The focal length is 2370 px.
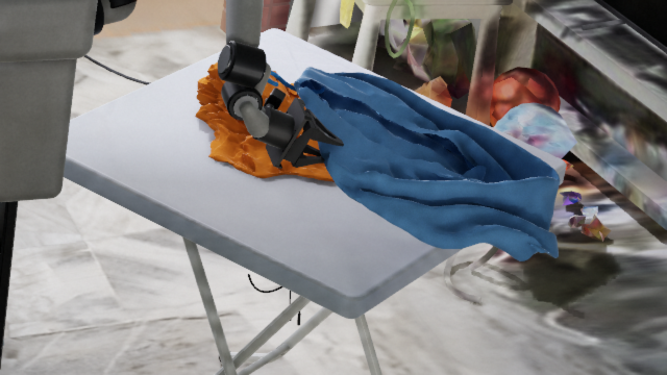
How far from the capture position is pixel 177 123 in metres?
4.548

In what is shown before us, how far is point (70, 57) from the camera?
3916 millimetres

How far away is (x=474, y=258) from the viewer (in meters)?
5.781

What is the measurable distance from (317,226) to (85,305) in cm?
118.2

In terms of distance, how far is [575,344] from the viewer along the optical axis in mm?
5501

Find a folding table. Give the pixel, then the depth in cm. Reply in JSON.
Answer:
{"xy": [115, 148], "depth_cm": 442.6}

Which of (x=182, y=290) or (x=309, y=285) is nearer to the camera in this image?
(x=309, y=285)

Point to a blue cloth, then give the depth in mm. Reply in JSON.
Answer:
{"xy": [489, 195], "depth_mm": 3948}

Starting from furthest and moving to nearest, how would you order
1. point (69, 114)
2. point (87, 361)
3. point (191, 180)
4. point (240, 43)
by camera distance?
point (87, 361) > point (191, 180) > point (69, 114) > point (240, 43)

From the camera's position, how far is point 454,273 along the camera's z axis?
5703mm

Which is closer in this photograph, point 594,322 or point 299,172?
point 299,172

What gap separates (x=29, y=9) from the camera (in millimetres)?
3830

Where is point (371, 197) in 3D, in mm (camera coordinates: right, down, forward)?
(62, 16, 3840)

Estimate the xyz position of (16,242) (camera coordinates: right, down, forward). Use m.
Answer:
(-0.738, 0.127, 5.517)

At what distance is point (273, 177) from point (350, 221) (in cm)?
19.3

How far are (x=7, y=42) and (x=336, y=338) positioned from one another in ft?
5.612

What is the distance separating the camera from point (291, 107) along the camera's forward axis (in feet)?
12.487

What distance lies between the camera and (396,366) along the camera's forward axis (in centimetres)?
529.9

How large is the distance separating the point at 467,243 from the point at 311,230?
470mm
